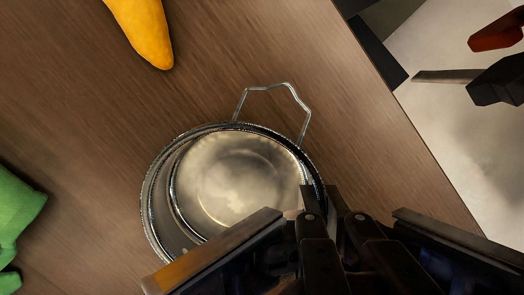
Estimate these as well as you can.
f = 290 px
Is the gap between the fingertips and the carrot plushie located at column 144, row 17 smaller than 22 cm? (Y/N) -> Y
